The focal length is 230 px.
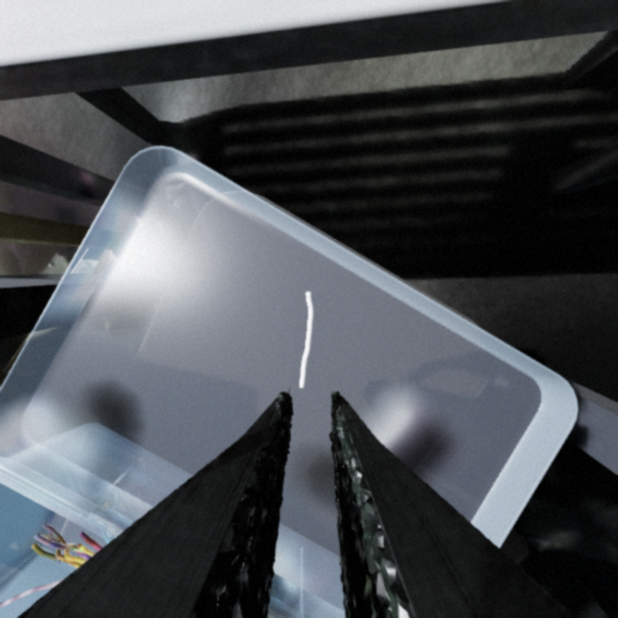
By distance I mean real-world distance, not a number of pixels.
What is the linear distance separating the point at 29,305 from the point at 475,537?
1.028 ft

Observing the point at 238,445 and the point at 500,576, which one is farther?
the point at 238,445

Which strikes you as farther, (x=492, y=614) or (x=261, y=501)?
(x=261, y=501)

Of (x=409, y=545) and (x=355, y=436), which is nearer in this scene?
(x=409, y=545)

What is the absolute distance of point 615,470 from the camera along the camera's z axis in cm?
17.7

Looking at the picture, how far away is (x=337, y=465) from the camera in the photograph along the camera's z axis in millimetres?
74

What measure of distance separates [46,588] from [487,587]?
0.351 m

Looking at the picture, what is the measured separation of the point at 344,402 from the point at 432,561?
0.175 ft

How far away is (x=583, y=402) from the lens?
20.6 cm

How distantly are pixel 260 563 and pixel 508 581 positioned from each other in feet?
0.197

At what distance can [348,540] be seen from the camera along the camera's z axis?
0.061 m

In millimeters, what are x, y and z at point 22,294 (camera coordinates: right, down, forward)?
(-240, -13, 189)

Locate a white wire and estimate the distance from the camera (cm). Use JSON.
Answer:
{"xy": [308, 333], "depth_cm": 12.9}

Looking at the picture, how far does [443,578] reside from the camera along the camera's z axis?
2.8 centimetres

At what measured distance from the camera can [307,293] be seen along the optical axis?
0.129m

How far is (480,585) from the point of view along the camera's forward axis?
0.027 m

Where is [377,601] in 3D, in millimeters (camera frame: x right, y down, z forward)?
(10, 44, 34)

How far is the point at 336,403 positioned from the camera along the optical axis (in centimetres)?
8.3
